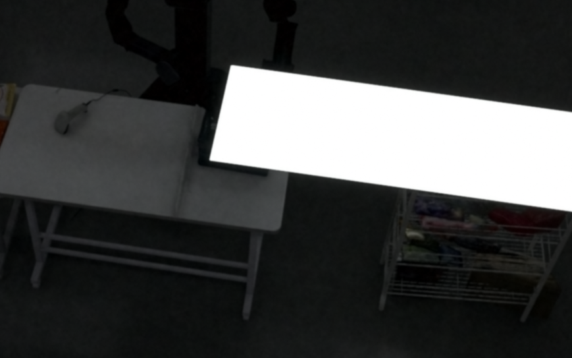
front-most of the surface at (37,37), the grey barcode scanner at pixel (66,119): the grey barcode scanner at pixel (66,119)
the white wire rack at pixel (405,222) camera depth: 4.36 meters
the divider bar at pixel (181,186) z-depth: 4.37 meters
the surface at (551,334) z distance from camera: 4.95 meters
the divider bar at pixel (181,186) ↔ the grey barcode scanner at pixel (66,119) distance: 0.58 meters
